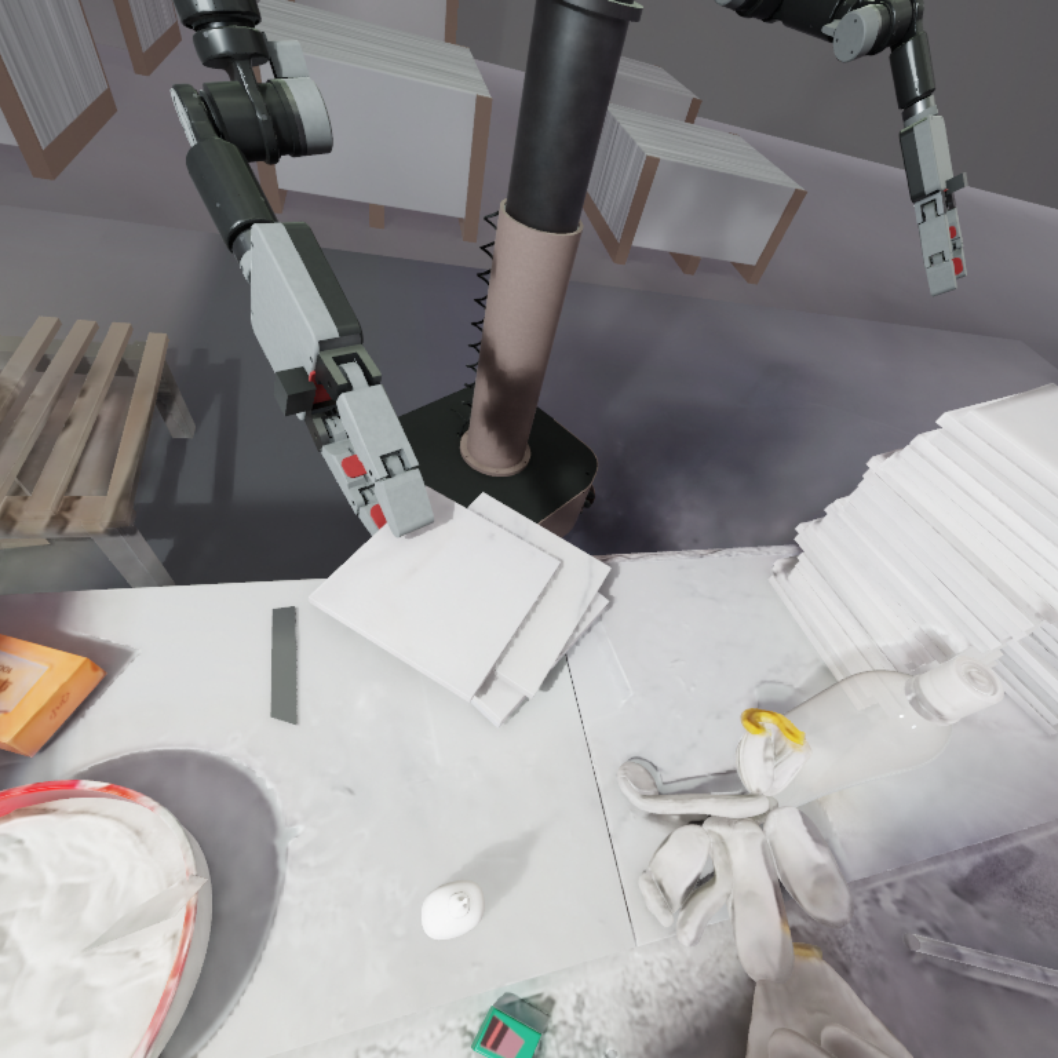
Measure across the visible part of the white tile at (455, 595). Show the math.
Physical size ≈ 15.0 cm
Endpoints: (367, 540), (514, 632)
Size in the image = √((514 - 367)² + (632 - 540)²) = 173 px
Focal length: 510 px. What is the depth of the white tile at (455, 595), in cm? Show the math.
Distance = focal length · physical size / size in the image = 510 · 15.0 / 173 = 44.2 cm
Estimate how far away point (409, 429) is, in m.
1.37
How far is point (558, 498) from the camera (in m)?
1.34
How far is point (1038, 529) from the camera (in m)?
0.34
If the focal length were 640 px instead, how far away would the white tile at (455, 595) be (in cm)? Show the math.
Distance = focal length · physical size / size in the image = 640 · 15.0 / 173 = 55.5 cm
